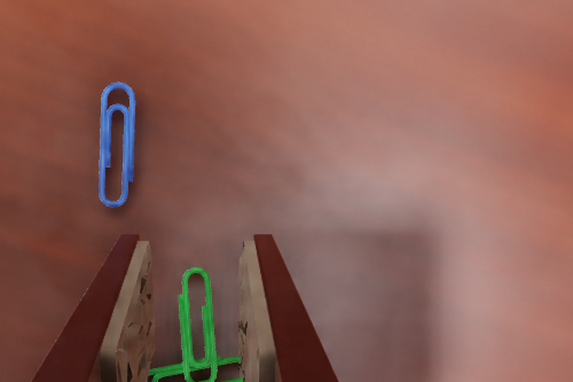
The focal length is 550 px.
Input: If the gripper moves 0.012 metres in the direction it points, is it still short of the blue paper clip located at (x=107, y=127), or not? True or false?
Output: true
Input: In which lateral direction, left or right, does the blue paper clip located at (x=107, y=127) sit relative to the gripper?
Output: left
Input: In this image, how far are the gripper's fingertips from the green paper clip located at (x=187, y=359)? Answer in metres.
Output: 0.026 metres
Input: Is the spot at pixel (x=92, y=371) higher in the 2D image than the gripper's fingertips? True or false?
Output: false
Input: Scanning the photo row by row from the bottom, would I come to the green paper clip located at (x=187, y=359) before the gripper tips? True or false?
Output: true
